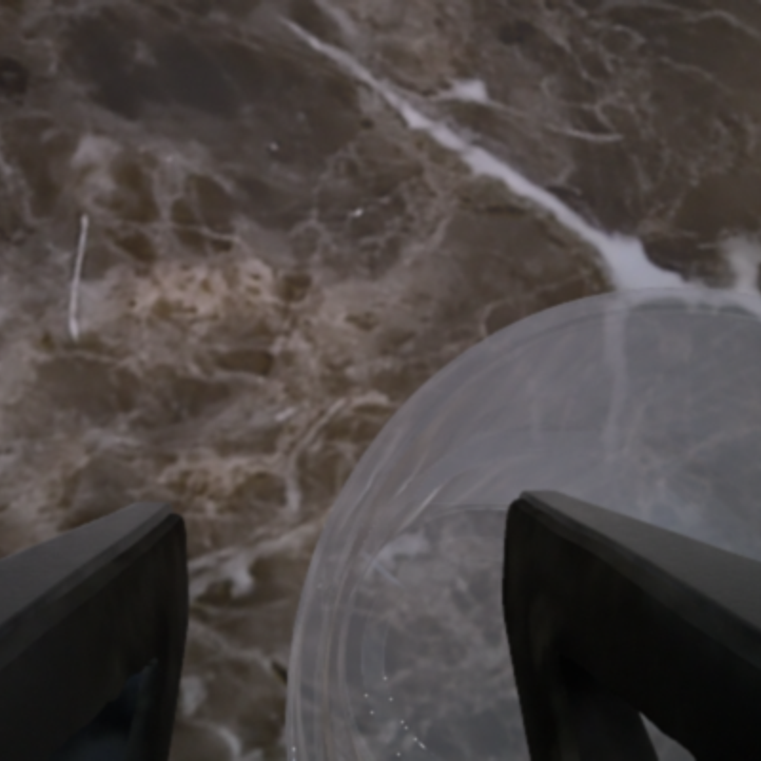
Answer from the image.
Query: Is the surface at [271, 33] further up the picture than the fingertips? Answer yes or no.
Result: Yes.
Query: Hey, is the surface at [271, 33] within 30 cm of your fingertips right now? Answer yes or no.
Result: Yes.
